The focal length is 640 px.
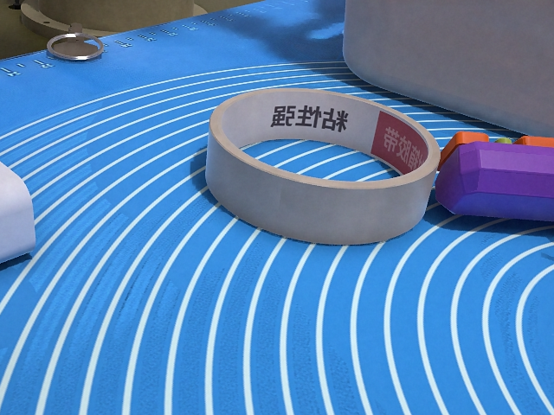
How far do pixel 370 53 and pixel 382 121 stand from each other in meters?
0.083

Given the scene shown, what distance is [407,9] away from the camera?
0.313 meters

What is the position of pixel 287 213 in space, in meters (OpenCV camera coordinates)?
(0.004, 0.002, 0.209)

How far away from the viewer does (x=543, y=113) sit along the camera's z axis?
29.9cm

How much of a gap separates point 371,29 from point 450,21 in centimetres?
4.2

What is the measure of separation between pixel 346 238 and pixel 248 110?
0.077 m

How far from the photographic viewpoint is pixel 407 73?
32.8 centimetres

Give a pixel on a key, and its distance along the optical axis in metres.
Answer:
(68, 51), 0.336 metres

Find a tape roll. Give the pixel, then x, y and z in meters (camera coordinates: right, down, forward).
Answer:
(231, 128), at (-0.018, -0.032, 0.255)

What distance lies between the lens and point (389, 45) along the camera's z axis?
327mm

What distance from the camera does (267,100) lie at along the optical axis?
0.871 ft

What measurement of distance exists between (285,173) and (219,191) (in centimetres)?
3.1

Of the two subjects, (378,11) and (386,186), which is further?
(378,11)

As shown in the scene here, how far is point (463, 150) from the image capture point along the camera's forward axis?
0.730ft

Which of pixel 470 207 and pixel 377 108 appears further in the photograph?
pixel 377 108

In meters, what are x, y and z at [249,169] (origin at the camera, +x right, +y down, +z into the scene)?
(-0.009, -0.013, 0.209)

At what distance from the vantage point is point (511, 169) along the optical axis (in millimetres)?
217

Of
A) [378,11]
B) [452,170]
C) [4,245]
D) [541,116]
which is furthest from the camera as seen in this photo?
[378,11]

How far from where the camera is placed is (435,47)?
0.314 meters
